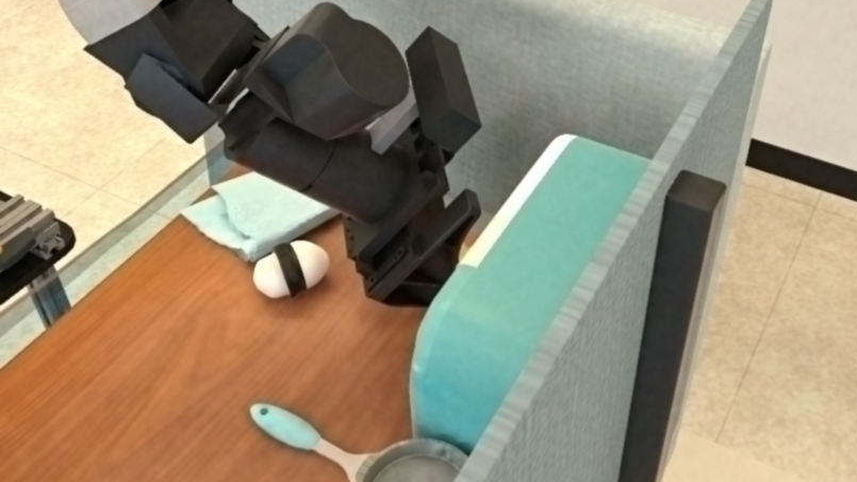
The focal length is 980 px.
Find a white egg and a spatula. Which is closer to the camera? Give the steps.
White egg: pixel (305, 259), depth ≈ 71.4 cm
Spatula: pixel (300, 429), depth ≈ 63.4 cm
Depths: 63.4 < 71.4
Closer: spatula
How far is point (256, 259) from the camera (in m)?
0.746
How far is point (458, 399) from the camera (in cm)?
52.7
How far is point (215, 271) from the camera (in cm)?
74.4
